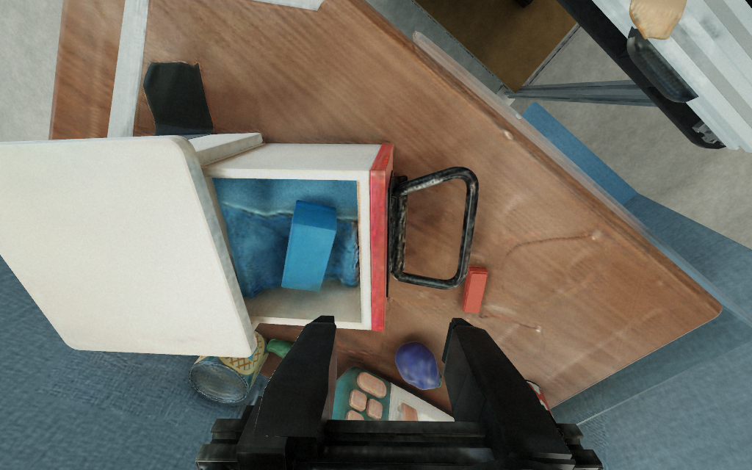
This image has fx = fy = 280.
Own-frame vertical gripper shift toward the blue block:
up
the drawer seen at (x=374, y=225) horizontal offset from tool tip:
left: 0.7cm
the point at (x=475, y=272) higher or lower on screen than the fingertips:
higher
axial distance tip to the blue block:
7.7cm
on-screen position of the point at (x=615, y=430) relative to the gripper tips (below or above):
below
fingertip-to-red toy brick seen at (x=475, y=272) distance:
16.7cm
